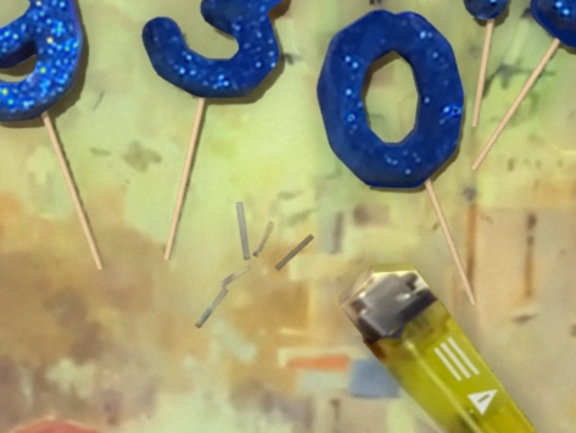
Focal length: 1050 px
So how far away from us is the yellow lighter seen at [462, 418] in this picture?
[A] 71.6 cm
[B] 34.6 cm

[B]

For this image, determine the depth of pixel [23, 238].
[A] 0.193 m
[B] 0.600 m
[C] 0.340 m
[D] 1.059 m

[C]

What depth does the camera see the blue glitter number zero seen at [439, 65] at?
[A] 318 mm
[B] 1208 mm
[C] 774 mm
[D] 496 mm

[A]

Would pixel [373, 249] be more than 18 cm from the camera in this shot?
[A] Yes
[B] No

[A]

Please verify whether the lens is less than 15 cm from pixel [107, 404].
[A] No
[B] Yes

[A]

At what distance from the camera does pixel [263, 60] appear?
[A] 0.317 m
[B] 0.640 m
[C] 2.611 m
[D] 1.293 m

[A]

